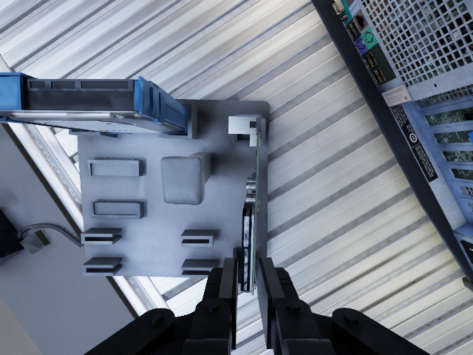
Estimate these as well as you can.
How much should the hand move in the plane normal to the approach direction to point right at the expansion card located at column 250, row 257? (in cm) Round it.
right: 1 cm, then down: 4 cm

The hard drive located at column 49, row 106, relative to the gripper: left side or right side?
left

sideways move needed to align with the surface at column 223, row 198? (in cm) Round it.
left: 2 cm

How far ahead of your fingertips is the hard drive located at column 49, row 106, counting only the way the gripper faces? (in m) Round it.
around 0.04 m

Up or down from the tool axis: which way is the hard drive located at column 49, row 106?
up

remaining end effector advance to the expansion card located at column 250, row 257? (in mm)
around 103 mm

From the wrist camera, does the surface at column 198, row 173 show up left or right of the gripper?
left

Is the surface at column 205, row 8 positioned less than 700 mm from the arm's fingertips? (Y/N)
Y

